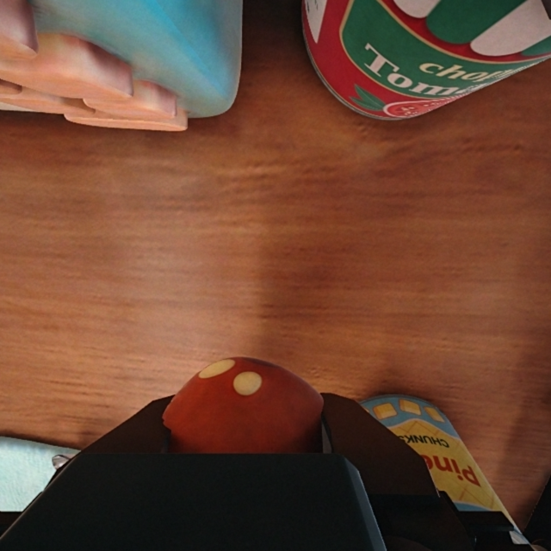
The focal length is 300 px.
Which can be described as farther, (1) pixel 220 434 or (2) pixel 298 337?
(2) pixel 298 337

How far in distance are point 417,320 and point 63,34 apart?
0.143 metres

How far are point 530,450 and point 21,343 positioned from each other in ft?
0.871

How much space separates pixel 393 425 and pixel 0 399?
0.663 ft

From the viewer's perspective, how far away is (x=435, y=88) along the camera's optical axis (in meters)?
0.070

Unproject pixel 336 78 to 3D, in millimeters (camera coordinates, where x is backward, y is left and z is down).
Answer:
(-94, -19, -61)

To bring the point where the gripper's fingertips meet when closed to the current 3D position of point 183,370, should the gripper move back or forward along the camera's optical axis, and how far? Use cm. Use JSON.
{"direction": "forward", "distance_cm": 5.5}

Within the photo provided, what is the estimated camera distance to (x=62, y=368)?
154 millimetres

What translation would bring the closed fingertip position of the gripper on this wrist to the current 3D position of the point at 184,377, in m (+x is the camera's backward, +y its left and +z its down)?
(-0.057, 0.039, 0.004)

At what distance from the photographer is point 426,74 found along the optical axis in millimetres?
64

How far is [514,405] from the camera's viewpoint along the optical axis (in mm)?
148

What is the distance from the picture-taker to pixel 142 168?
12.1cm

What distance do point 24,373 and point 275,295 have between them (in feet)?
0.453

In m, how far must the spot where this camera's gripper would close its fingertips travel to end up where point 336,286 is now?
0.066

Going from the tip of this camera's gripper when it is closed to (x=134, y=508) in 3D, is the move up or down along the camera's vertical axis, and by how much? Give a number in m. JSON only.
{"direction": "up", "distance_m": 0.030}

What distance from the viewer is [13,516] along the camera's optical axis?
0.186 ft

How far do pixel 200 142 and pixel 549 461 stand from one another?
23.2 cm

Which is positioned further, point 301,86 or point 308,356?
point 308,356

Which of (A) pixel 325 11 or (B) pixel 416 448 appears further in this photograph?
(B) pixel 416 448

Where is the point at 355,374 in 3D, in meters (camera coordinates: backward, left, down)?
(-0.147, -0.039, 0.048)

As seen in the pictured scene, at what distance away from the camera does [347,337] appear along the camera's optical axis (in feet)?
0.462

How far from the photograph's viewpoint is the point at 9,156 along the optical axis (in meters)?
0.122

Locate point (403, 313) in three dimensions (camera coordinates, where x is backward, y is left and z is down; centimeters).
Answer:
(-13.6, -5.7, 1.7)

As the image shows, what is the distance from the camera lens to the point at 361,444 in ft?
0.213

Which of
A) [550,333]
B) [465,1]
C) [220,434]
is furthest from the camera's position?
[550,333]

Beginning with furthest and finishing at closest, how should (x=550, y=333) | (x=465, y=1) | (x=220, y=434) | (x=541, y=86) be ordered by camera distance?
(x=550, y=333) → (x=541, y=86) → (x=220, y=434) → (x=465, y=1)

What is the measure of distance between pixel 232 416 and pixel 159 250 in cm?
8.4
